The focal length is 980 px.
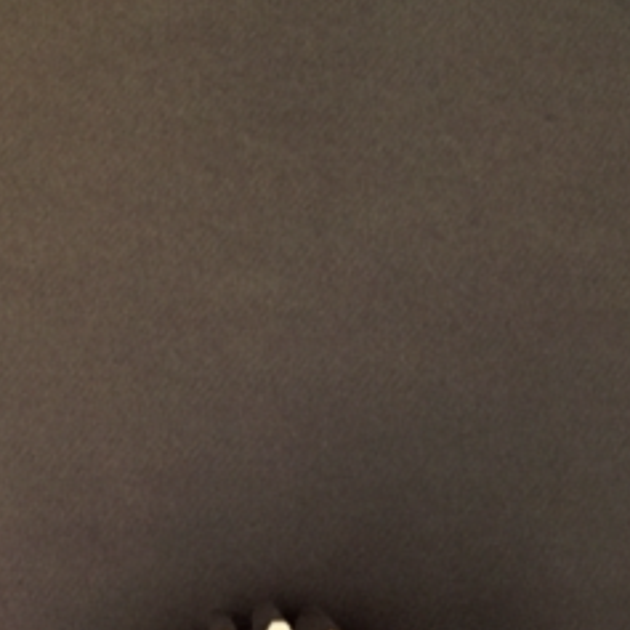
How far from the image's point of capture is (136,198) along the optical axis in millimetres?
173

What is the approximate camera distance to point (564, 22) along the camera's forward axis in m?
0.189

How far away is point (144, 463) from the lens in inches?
6.52

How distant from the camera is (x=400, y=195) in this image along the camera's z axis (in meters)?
0.179

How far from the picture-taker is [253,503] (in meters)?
0.167

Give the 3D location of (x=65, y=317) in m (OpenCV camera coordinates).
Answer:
(-0.044, 0.000, 0.168)

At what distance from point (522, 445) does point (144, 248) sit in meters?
0.074

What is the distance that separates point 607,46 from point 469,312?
57 mm

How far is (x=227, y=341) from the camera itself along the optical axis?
17.1cm

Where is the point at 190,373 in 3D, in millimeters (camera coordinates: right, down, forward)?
(-22, 10, 169)

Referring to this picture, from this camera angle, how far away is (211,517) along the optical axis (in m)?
0.166

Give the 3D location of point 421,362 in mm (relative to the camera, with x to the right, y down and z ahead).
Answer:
(18, 8, 175)

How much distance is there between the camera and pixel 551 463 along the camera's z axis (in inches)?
6.90

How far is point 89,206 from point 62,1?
39 mm

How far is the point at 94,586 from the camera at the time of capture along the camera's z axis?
0.161m
